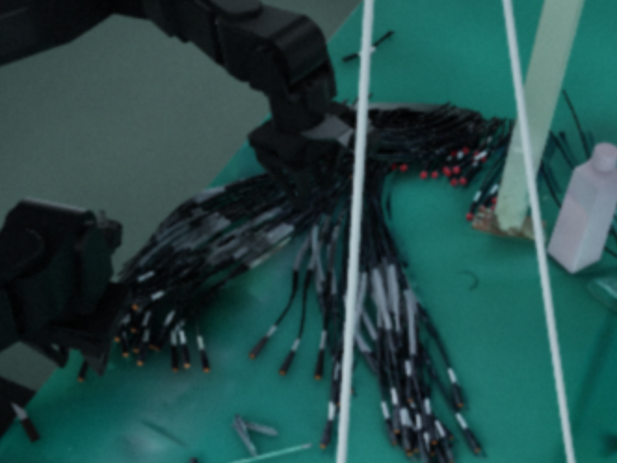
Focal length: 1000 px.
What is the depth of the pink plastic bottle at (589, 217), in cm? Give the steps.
Real size ≈ 6.6 cm
Endpoints: (561, 208), (610, 224)
Size in the image = √((610 - 561)² + (224 - 208)²) = 52 px
Distance = focal length · real size / size in the image = 1000 · 6.6 / 52 = 126.9 cm
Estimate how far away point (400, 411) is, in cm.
113.9
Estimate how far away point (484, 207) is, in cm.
138.2
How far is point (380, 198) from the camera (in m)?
1.374
